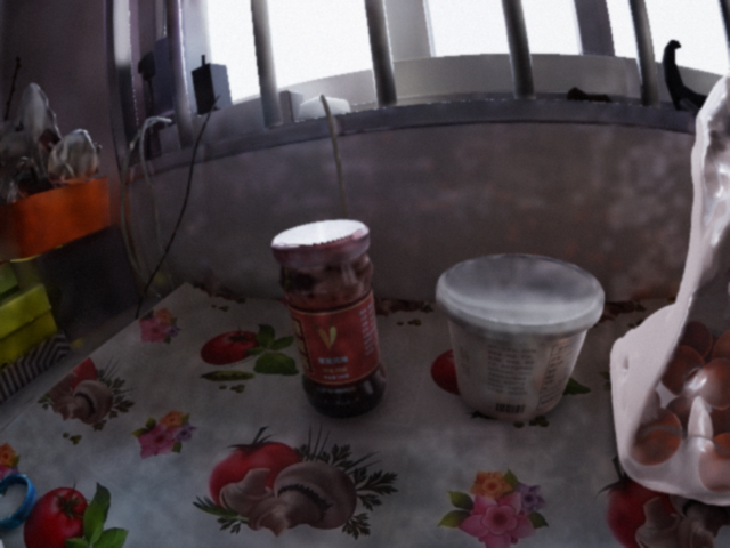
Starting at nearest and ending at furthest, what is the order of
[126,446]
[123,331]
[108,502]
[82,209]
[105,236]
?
[108,502]
[126,446]
[123,331]
[82,209]
[105,236]

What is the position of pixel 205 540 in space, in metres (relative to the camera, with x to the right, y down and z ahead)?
(-0.093, 0.156, 0.152)

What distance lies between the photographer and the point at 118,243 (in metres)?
0.48

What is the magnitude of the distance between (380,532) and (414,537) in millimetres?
19

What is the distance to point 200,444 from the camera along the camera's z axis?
0.23 meters

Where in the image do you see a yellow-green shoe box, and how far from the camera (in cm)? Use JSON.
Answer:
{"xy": [10, 347], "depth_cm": 28.4}

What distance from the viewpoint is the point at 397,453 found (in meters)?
0.21

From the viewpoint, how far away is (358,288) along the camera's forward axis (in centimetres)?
22.0

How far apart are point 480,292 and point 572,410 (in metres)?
0.12

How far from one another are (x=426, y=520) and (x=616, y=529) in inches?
4.37

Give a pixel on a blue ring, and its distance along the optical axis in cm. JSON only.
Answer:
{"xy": [30, 493], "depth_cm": 14.7}

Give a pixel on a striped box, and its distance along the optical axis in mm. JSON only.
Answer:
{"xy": [50, 348], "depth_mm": 342}

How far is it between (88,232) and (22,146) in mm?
236

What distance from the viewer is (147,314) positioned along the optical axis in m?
0.38

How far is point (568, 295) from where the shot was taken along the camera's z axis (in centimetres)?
20.6

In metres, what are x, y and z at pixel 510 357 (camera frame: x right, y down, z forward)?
(0.088, 0.051, 0.198)

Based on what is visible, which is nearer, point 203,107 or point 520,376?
point 520,376

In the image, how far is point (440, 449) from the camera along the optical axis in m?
0.21

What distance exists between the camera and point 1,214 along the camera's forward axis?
29.6 cm

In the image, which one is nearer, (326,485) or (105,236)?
(326,485)
